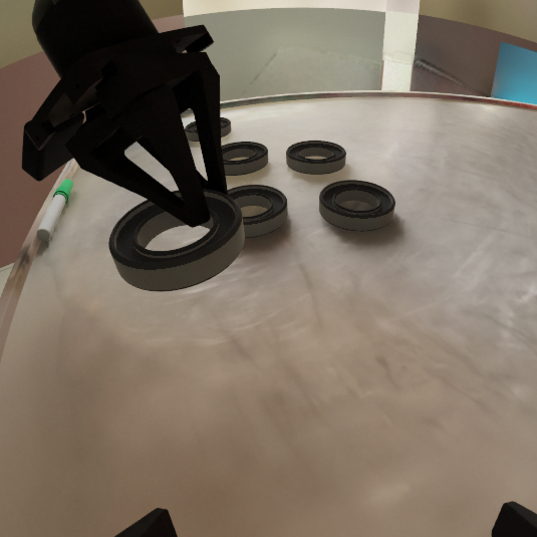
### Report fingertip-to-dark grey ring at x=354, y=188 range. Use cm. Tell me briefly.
About 33.1 cm from the dark grey ring at x=354, y=188.

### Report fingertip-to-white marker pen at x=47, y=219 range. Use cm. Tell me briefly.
About 41.9 cm from the white marker pen at x=47, y=219.

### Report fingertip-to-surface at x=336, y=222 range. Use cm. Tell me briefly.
About 28.1 cm from the surface at x=336, y=222.

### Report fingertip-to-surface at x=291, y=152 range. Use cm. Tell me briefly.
About 43.2 cm from the surface at x=291, y=152.

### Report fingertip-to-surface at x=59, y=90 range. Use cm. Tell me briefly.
About 18.8 cm from the surface at x=59, y=90.

